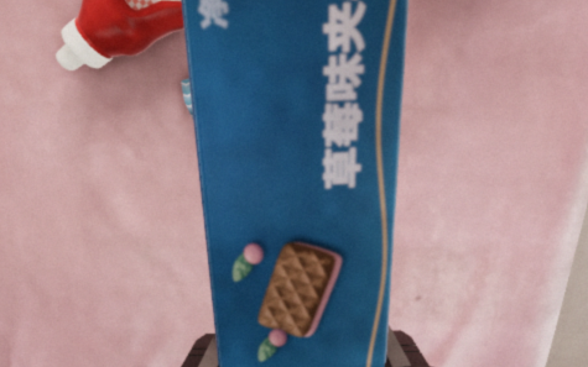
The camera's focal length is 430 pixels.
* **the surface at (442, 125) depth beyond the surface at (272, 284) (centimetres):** 29
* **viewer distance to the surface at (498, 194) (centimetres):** 42
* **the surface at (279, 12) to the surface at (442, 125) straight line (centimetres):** 34
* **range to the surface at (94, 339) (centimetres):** 49
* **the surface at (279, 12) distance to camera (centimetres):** 8
